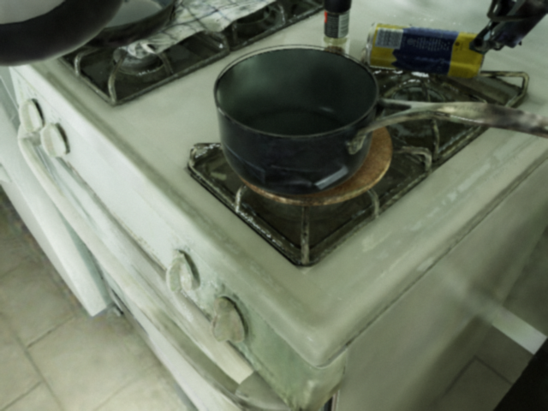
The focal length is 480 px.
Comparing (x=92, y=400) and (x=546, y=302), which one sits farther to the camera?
(x=92, y=400)

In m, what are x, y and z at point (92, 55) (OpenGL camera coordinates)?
(-0.315, 0.260, -0.839)

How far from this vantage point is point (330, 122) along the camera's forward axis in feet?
1.88

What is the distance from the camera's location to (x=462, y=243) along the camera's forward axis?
0.55 m

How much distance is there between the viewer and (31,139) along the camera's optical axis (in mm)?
869

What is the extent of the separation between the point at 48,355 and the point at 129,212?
1.00m

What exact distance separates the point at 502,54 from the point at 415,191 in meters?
0.33

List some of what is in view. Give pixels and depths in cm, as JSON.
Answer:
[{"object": "burner knob", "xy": [177, 277], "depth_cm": 56.3}, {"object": "dark grey saucepan", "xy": [265, 139], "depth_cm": 43.9}, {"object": "frying pan", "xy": [151, 26], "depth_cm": 71.0}, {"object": "grate", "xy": [86, 51], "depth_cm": 73.4}]

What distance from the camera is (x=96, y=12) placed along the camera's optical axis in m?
0.15

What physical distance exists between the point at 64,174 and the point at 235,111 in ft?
1.54

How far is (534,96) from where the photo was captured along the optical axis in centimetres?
67.0

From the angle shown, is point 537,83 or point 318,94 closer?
point 318,94

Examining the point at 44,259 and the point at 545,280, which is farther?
the point at 44,259

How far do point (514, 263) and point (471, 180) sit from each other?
1.445 feet

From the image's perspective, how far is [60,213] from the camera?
3.715ft

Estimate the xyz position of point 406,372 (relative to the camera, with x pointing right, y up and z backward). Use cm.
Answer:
(20.7, -26.0, -75.8)

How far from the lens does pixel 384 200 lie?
0.55 m

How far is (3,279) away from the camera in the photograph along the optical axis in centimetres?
161.4
